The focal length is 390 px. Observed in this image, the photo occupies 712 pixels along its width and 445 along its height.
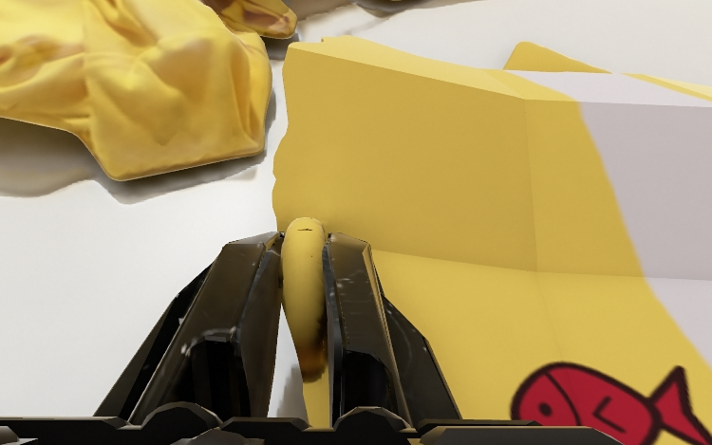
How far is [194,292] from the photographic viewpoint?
2.41 inches

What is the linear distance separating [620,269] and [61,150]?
19.6 cm

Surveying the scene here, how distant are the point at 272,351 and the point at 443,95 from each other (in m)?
0.089

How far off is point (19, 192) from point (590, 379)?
0.186 meters

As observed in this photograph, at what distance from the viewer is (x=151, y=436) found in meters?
0.024

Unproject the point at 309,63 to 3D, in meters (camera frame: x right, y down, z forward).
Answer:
(-0.014, -0.047, 0.110)

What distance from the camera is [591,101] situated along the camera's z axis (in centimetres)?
13.2

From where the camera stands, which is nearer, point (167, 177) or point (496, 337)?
point (496, 337)

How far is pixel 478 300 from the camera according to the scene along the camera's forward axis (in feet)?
0.347

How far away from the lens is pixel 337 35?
8.23 inches

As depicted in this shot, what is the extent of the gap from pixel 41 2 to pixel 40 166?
71 mm

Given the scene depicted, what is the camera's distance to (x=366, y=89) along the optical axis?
0.114 m

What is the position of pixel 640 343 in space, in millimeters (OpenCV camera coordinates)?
(71, 30, 107)

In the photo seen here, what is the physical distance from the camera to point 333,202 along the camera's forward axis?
0.335 ft

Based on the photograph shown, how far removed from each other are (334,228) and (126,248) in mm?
75

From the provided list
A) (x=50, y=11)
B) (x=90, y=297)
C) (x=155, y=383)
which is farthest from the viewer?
(x=50, y=11)

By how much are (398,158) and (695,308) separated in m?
0.088

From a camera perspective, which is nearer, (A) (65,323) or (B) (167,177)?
(A) (65,323)

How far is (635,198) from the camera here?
0.124 meters

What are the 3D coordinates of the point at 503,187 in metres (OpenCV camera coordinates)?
(0.043, -0.011, 0.119)

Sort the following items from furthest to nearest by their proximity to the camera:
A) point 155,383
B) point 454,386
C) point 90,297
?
point 90,297
point 454,386
point 155,383

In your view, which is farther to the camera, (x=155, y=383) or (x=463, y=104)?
(x=463, y=104)

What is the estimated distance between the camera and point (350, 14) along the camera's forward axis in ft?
0.732
